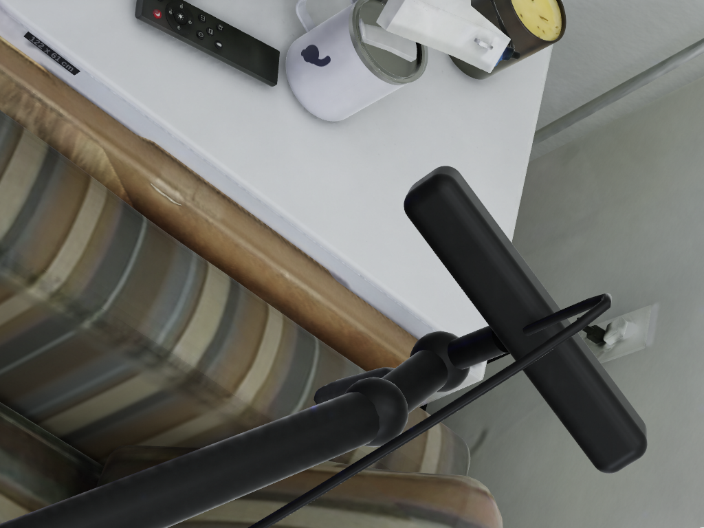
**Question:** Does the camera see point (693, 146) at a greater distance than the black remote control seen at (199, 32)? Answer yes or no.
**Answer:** yes

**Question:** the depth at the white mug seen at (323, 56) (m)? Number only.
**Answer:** 1.41

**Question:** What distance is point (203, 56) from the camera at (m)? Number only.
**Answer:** 1.38

